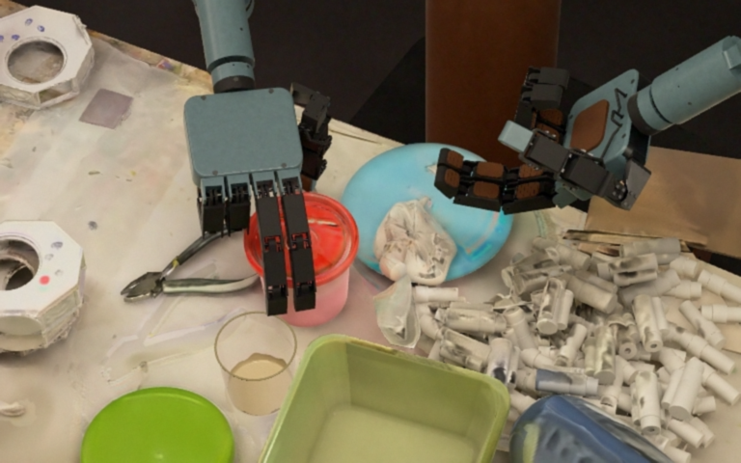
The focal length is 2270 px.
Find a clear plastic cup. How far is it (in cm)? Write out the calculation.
Position in the image: (260, 387)
Endpoints: (255, 311), (255, 416)
Apparent size = 416 - 311 = 105 px
Physical size ≈ 10.6 cm
Distance = focal length × physical size / apparent size = 2270 × 10.6 / 105 = 229.2 cm
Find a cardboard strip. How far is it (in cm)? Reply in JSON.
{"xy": [604, 237], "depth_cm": 239.3}
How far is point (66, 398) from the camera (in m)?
2.30
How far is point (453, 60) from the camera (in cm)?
263.1
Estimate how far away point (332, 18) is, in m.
3.56
